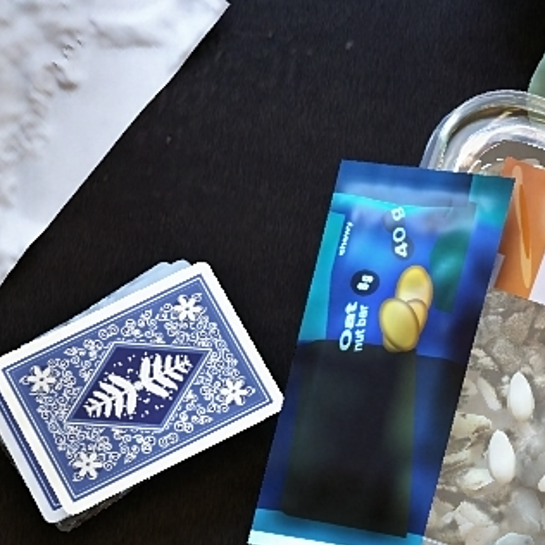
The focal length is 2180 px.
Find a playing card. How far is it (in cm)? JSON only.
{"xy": [171, 361], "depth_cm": 78.3}
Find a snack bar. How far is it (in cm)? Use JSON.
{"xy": [402, 283], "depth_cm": 73.4}
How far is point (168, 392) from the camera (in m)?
0.78
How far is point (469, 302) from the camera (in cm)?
73.8
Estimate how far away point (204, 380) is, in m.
0.78
